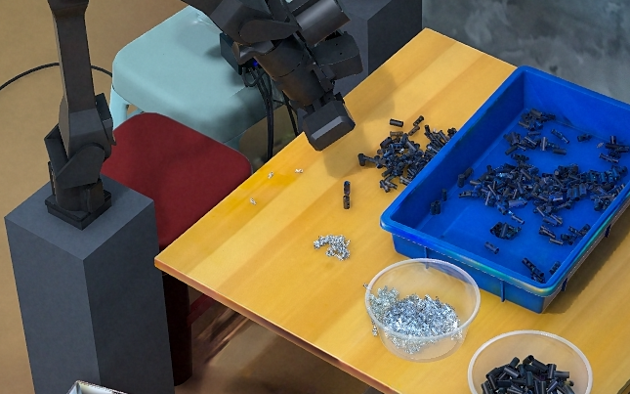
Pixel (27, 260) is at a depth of 268 centimeters.
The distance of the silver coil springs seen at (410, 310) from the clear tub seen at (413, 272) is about 5 centimeters.
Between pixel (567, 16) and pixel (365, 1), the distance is 58 centimeters.
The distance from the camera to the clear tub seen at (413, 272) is 249 centimeters.
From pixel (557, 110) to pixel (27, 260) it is 74 centimeters.
